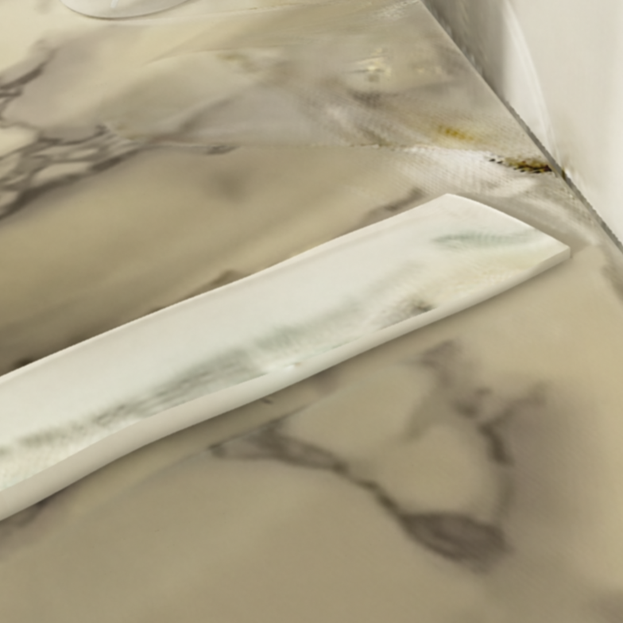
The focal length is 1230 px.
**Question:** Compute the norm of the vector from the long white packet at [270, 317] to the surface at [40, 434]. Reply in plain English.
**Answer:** distance from the long white packet at [270, 317] to the surface at [40, 434] is roughly 4.4 cm

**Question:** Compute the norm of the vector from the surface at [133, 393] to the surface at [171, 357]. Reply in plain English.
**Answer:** distance from the surface at [133, 393] to the surface at [171, 357] is roughly 0.9 cm

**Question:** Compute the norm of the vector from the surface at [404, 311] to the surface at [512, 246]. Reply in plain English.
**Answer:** distance from the surface at [404, 311] to the surface at [512, 246] is roughly 2.6 cm

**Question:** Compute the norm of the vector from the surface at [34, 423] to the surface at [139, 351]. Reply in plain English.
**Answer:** distance from the surface at [34, 423] to the surface at [139, 351] is roughly 2.2 cm

